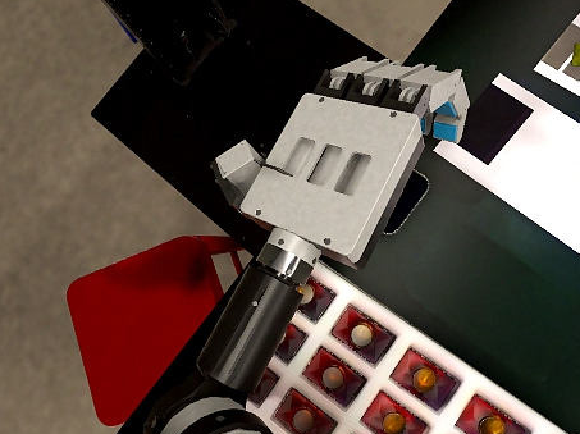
Tell me how far it is between pixel [150, 380] and the white sheet at [570, 173]. Tell me briefly. -> It comes to 73.9cm.
What distance is the white sheet at [570, 173] from the camera at? Tell me briefly. -> The camera is 42.8cm from the white sheet at [570, 173].
Tell me the distance from the viewpoint to pixel [220, 338]. Tell me briefly. -> Its depth is about 27.4cm.
